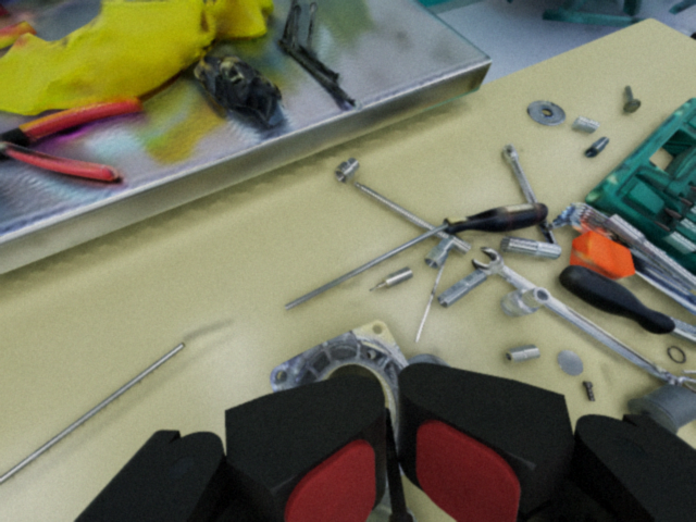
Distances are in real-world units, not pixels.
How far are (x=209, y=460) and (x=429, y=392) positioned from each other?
0.07 m

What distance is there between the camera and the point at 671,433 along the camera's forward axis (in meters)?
0.07

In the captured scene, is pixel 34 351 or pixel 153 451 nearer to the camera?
pixel 153 451

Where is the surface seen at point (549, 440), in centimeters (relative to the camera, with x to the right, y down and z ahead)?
(5.8, 5.2, 6.9)

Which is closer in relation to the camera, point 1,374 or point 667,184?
point 1,374

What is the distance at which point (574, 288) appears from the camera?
21.9 cm

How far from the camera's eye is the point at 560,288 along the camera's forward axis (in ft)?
0.77

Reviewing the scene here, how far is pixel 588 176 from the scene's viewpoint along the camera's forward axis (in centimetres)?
29.2

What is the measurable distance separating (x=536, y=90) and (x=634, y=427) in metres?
0.46

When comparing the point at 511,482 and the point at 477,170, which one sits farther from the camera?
the point at 477,170

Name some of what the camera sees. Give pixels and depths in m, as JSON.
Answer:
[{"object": "long silver socket", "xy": [471, 283], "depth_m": 0.223}, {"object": "black handled driver", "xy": [570, 277], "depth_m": 0.218}, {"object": "silver combination wrench", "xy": [649, 365], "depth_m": 0.203}, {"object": "red handled pliers", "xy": [9, 147], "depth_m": 0.214}]

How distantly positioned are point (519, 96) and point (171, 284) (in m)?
0.51

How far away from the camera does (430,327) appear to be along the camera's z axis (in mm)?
221

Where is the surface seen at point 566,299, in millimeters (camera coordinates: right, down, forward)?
(211, 37, 232)

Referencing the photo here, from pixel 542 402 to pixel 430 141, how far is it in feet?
1.02

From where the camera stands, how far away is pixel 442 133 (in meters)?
0.32

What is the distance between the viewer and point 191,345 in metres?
0.21

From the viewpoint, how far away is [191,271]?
24.1cm
